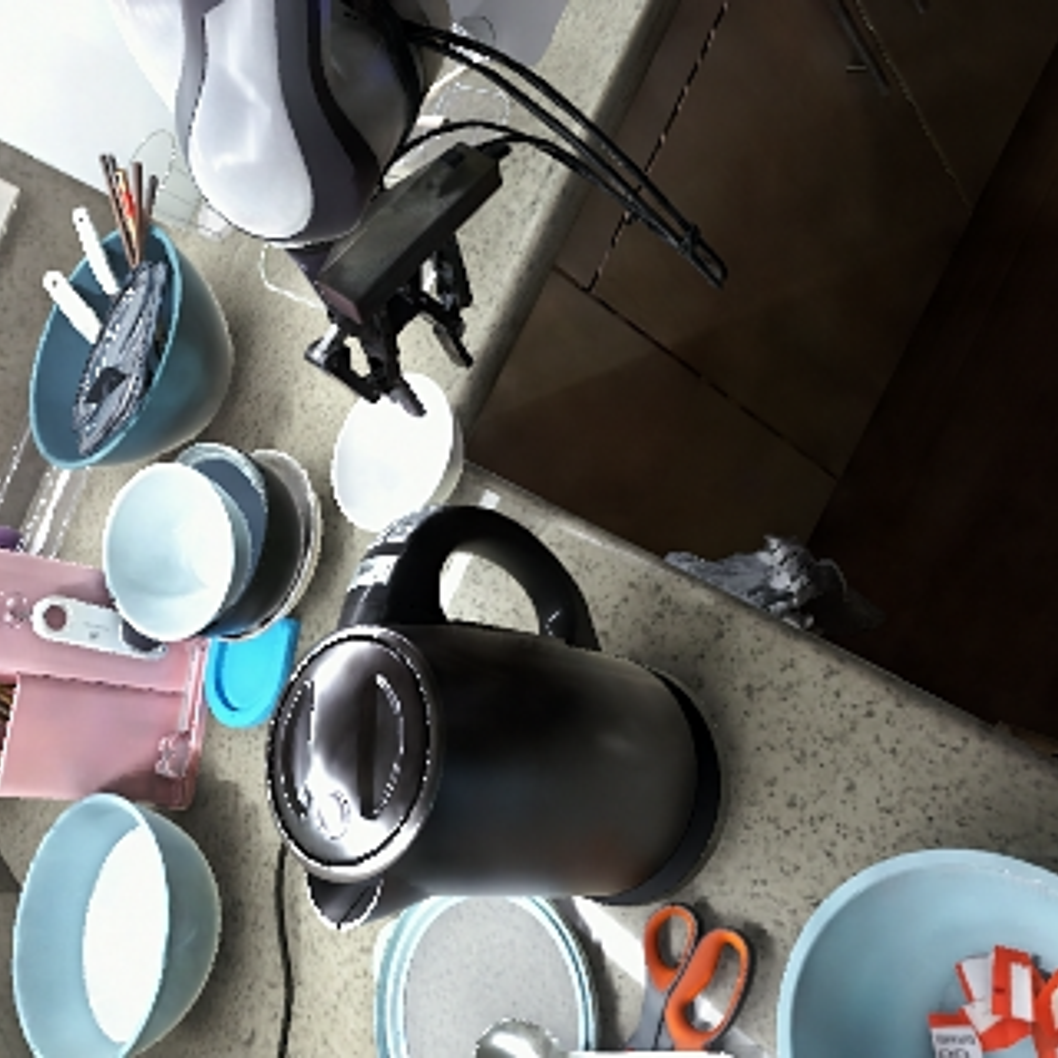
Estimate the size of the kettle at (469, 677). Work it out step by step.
Physical span ≈ 21.1 cm
Opposite edges: (447, 503), (497, 899)
Apparent span = √((497 - 447)² + (899 - 503)²) = 399 px
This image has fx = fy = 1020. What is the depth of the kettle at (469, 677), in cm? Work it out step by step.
Depth = focal length × physical span / apparent span = 1020 × 21.1 / 399 = 53.9 cm
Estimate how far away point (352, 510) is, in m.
0.810
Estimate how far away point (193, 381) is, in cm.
97.1
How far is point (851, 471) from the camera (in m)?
1.533
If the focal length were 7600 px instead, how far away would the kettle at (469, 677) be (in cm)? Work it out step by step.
Depth = focal length × physical span / apparent span = 7600 × 21.1 / 399 = 401.9 cm
